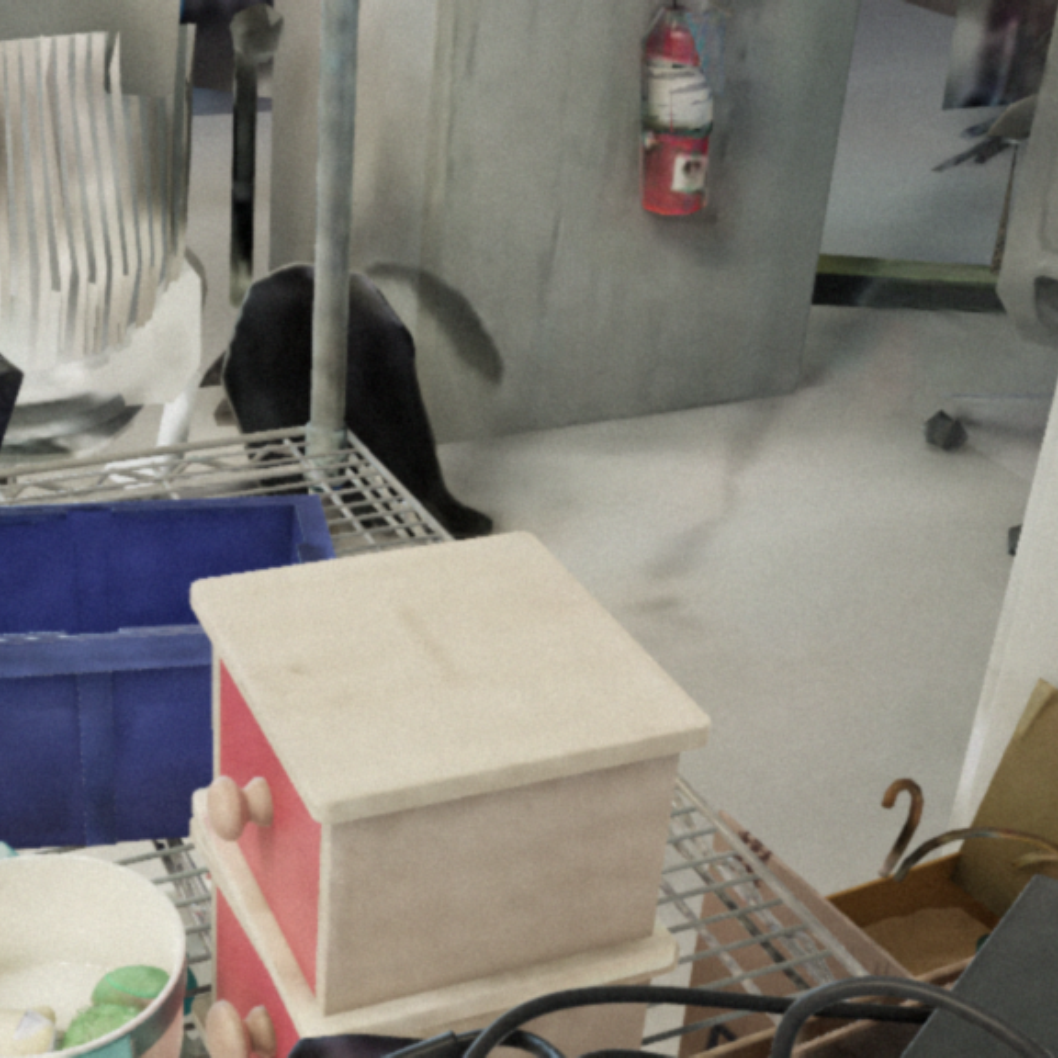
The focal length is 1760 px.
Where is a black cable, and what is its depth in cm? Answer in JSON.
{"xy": [1027, 1047], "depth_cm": 38.0}
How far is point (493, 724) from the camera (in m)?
0.607
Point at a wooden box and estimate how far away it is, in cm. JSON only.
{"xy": [379, 812], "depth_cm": 57.4}
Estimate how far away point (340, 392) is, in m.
1.295
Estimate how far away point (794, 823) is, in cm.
210.4
